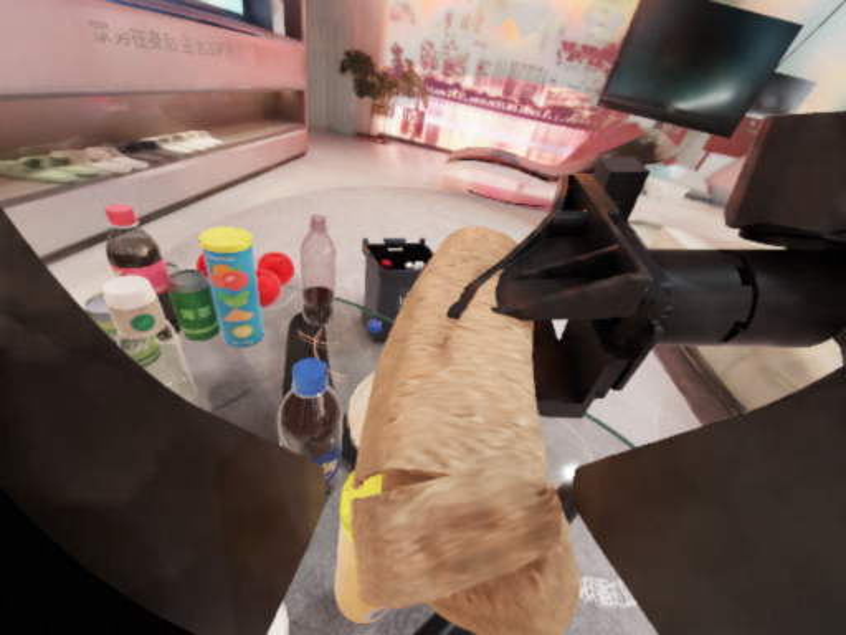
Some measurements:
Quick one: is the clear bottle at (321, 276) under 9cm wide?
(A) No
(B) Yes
B
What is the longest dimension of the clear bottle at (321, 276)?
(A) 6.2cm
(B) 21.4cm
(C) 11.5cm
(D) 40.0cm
B
